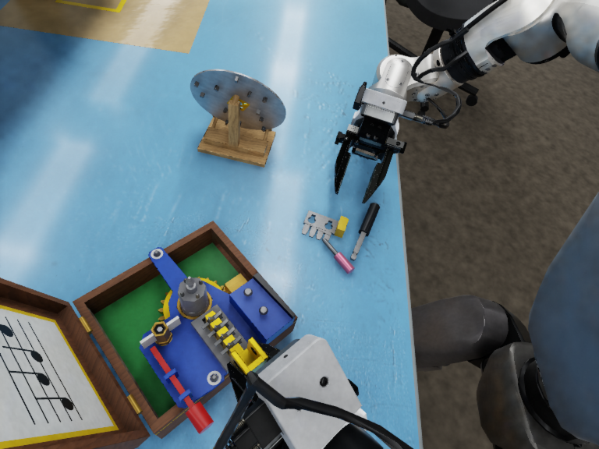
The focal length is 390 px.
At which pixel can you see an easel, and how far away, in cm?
[232, 139], 54.6 cm

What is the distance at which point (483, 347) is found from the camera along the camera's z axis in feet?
1.784

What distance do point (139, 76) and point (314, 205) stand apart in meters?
0.376

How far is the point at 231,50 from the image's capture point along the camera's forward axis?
0.717 m

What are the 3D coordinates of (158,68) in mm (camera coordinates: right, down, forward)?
(-240, -267, 660)

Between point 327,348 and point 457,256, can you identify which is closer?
point 327,348

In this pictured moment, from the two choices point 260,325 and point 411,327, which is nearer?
point 260,325

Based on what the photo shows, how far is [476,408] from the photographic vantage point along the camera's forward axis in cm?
117.7

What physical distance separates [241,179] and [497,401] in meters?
0.431

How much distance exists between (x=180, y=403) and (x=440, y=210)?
146.8cm

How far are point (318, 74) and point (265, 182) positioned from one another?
11.19 inches

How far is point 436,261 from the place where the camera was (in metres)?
1.463

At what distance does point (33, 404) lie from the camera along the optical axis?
243 mm

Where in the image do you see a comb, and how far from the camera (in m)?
[336,227], 0.517 m

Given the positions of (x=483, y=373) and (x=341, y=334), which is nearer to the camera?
(x=341, y=334)

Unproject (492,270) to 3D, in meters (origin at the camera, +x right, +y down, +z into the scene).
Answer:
(0.737, 0.174, 1.476)

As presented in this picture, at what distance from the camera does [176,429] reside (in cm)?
36.5

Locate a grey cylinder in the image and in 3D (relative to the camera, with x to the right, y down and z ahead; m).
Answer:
(193, 304), at (-0.098, 0.074, 0.357)

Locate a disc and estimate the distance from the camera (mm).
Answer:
[221,86], 495 mm

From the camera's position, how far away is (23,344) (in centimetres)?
27.9

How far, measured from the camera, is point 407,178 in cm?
169.1
